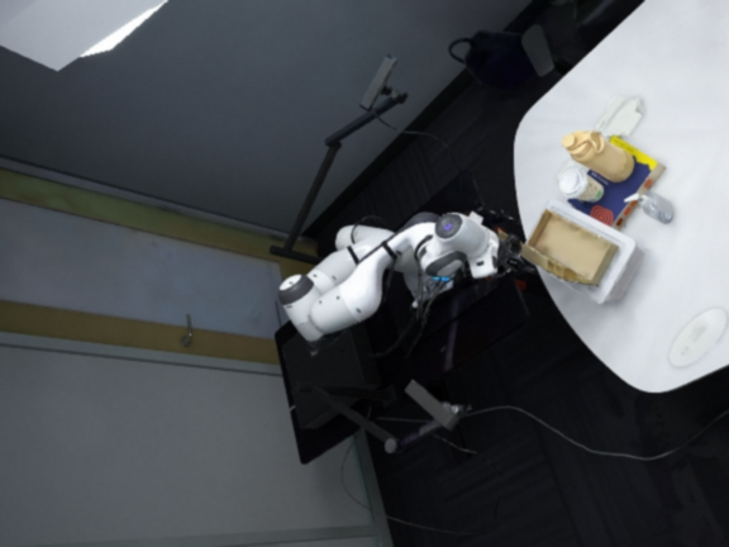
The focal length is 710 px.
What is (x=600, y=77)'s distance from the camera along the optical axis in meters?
2.262

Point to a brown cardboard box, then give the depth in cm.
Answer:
[553, 250], 212.4 cm

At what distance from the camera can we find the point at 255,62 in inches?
129.25

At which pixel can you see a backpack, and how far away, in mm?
[500, 65], 3206 mm

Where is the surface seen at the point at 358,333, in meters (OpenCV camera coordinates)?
(-0.021, 0.223, 2.625)

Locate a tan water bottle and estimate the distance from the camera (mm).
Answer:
(623, 166), 2031 mm

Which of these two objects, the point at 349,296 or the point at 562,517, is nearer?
the point at 349,296

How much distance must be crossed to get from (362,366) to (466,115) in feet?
5.723

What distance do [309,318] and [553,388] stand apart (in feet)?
5.055

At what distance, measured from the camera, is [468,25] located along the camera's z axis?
3417 mm

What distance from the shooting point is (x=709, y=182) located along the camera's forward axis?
6.349ft

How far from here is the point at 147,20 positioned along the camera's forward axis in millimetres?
2966

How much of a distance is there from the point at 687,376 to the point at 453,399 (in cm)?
164.2

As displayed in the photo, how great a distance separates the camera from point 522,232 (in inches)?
130.21

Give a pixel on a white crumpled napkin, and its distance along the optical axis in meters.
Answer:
(625, 110), 2.156 meters

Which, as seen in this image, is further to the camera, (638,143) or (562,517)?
(562,517)

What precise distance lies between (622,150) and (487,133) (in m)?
1.586

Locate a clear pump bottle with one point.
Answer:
(658, 205)

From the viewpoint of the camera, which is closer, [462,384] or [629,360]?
[629,360]

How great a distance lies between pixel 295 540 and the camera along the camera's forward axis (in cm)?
320.5

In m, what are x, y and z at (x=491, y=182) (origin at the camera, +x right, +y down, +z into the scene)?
(0.630, -0.447, 3.504)

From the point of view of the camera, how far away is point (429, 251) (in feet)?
5.766
